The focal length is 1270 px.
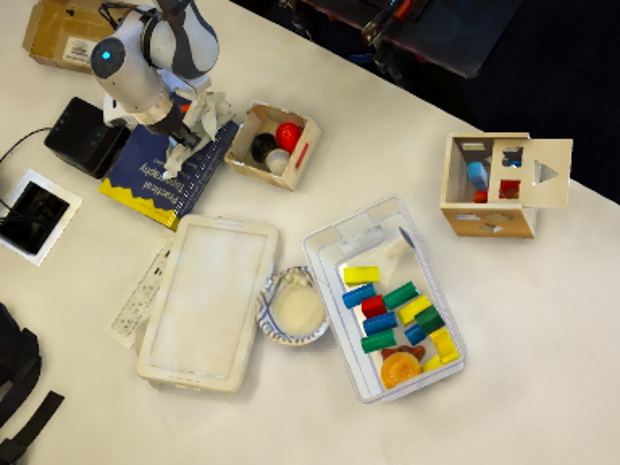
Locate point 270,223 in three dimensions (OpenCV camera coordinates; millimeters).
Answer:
(-75, -17, 2406)

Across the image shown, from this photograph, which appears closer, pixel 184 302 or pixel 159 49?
pixel 159 49

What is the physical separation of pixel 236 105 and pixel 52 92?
427 mm

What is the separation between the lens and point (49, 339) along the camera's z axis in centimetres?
247.2

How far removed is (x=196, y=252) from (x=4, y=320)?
1.340 feet

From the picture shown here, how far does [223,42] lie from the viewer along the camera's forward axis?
2.585 meters

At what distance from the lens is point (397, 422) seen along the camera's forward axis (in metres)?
2.191

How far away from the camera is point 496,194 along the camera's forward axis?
2.135m

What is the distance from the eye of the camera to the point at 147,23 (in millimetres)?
2185

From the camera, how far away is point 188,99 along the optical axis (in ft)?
8.414

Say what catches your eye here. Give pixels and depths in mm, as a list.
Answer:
- clear bin (325, 268): 2273 mm
- white rectangular container (226, 291): 2353 mm
- small wooden box (270, 117): 2483 mm
- wooden shape sorter box (457, 213): 2235 mm
- black pouch (4, 354): 2438 mm

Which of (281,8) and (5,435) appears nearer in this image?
(5,435)

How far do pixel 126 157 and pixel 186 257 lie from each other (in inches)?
10.11

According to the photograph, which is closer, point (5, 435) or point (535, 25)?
point (5, 435)

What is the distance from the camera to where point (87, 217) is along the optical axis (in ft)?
8.341

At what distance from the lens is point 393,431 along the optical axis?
2188mm

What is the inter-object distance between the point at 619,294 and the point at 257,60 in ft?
2.850

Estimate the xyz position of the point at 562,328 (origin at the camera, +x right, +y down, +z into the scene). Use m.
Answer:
(0.429, 0.163, 2.156)
